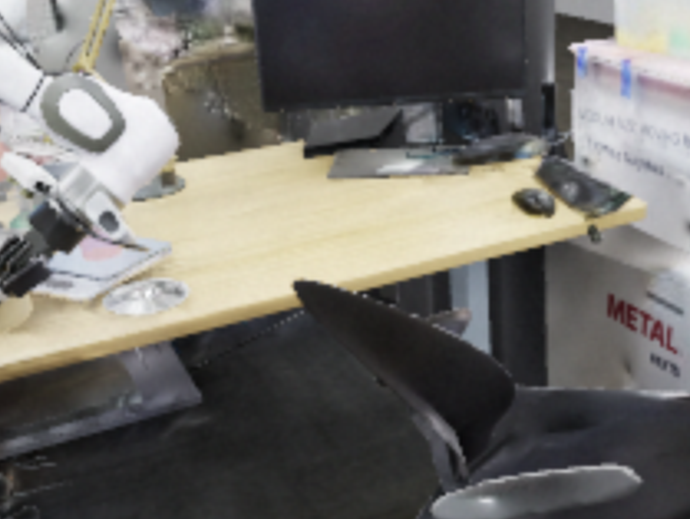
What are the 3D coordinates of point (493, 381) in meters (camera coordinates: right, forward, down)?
(0.197, 1.311, 0.162)

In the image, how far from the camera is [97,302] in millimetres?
1496

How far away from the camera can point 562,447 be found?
1557mm

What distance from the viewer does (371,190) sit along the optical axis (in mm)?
1865

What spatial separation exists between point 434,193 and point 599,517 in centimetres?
67.5

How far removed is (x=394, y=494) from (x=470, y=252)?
0.928 metres

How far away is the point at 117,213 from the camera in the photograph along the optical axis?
1.387 m

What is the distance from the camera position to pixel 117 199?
1.398 m

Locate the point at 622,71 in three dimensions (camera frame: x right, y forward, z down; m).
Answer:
(0.510, 1.804, -0.346)

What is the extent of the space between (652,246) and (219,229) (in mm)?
831

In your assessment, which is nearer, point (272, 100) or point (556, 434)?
point (556, 434)

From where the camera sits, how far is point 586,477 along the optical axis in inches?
53.47

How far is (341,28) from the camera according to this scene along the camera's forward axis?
1.890 metres

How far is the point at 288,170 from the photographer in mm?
2020

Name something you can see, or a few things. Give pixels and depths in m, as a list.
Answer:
- office chair [576, 447]: 1.553 m

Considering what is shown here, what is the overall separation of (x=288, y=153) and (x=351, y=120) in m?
0.191
